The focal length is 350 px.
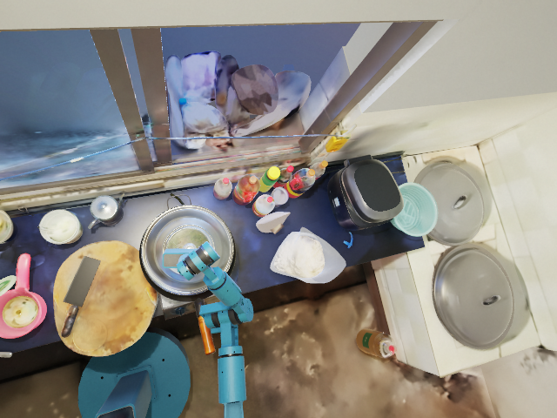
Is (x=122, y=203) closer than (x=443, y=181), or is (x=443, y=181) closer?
(x=122, y=203)

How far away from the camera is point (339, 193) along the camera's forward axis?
1.650 m

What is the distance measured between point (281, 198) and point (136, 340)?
847 mm

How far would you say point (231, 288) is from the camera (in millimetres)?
1014

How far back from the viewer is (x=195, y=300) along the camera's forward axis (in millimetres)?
1327

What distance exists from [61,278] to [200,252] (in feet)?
2.597

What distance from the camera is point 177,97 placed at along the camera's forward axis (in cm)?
146.7

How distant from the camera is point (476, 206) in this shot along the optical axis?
208.3 centimetres

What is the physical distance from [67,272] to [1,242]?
0.253 m

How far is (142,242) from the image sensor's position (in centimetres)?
130.2

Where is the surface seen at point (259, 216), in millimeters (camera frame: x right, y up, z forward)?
(-88, -35, 1646)

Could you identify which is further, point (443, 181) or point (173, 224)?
point (443, 181)

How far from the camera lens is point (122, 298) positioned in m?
1.401

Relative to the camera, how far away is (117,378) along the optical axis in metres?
1.824

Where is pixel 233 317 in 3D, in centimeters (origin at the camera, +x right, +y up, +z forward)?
(-14.2, -34.3, 110.4)

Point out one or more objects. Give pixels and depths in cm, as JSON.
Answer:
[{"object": "white bag", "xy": [287, 257], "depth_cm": 157.5}, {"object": "black wok", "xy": [200, 301], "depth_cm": 131.3}, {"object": "white tub", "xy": [72, 231], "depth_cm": 139.9}, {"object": "round wooden chopping board", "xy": [131, 299], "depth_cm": 140.9}, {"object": "grey lidded pot", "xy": [464, 289], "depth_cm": 190.6}, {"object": "black rice cooker", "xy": [359, 179], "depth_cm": 159.1}]

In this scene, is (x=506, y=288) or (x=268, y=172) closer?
(x=268, y=172)

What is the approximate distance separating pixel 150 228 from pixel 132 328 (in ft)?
1.381
